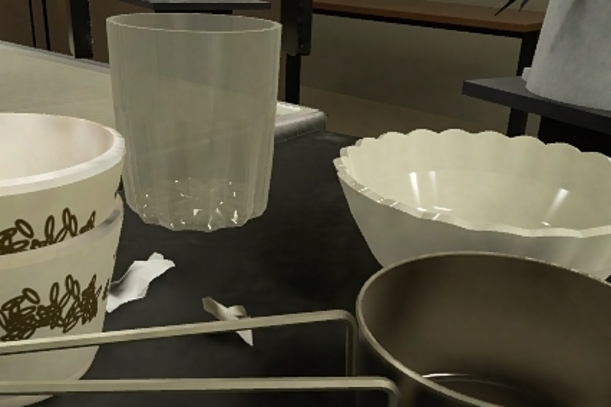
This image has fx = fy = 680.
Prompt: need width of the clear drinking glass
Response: 6.7 centimeters.

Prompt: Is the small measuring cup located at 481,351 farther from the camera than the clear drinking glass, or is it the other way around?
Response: The clear drinking glass.

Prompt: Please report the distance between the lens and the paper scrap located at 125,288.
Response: 23.5 centimeters.

